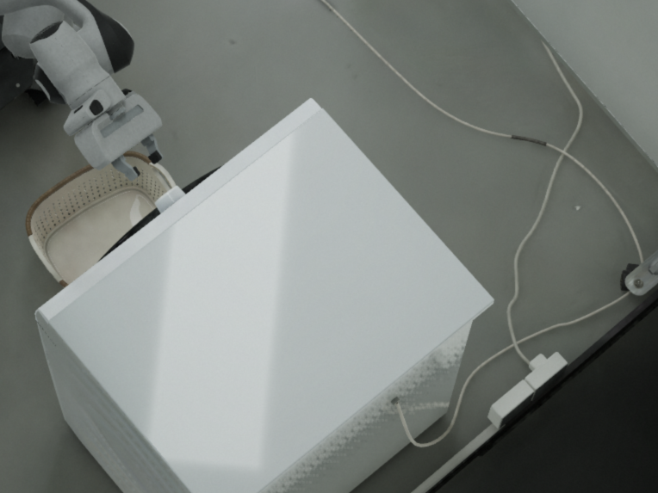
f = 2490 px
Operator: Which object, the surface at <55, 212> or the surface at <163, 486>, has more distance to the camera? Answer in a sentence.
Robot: For the surface at <55, 212> versus the surface at <163, 486>, the deeper object is the surface at <55, 212>.
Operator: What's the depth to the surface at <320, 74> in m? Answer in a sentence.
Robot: The distance from the camera to the surface at <320, 74> is 5.24 m.
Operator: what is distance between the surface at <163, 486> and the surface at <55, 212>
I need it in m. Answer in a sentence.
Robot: The 3D distance between the surface at <163, 486> and the surface at <55, 212> comes to 0.92 m.
